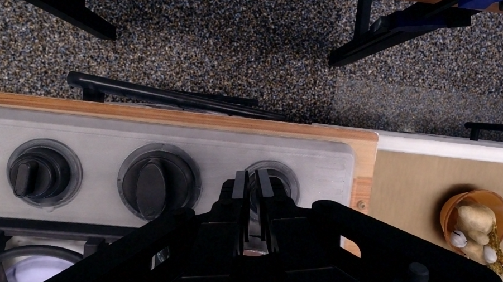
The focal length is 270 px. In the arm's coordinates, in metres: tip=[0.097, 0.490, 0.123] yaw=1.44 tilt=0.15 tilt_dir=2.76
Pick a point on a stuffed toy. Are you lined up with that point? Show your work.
Stuffed toy: at (479, 238)
Spot straight below the gripper: (248, 170)
Offset right in the picture ~ 0.240 m
Offset up in the picture ~ -0.100 m
Picture right, in the arm's axes = (cos(yaw), sin(yaw)) = (cos(1.44), sin(1.44)) = (0.130, 0.991)
Picture up, in the arm's axes = (-sin(yaw), cos(yaw)) = (-0.991, 0.130)
Move = offset right * picture right + offset up * picture up = 0.240 * (0.130, 0.991) + (-0.100) * (-0.991, 0.130) = (0.130, 0.225) m
Target = tip + move = (0.097, 0.490) + (0.130, 0.225) = (0.227, 0.715) m
Distance to move = sqrt(0.130**2 + 0.225**2) = 0.260 m
Lined up (within 0.02 m)? 0.260 >= 0.02, so no
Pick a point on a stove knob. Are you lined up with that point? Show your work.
Stove knob: at (39, 166)
Spot straight below the gripper: (248, 170)
Offset right in the picture ~ -0.136 m
Offset up in the picture ~ 0.014 m
Picture right, in the arm's axes = (cos(yaw), sin(yaw)) = (cos(1.44), sin(1.44)) = (0.130, 0.991)
Picture up, in the arm's axes = (-sin(yaw), cos(yaw)) = (-0.991, 0.130)
Move = offset right * picture right + offset up * picture up = -0.136 * (0.130, 0.991) + 0.014 * (-0.991, 0.130) = (-0.032, -0.133) m
Target = tip + move = (0.097, 0.490) + (-0.032, -0.133) = (0.065, 0.357) m
Distance to move = sqrt((-0.032)**2 + (-0.133)**2) = 0.137 m
Lined up (within 0.02 m)? 0.137 >= 0.02, so no
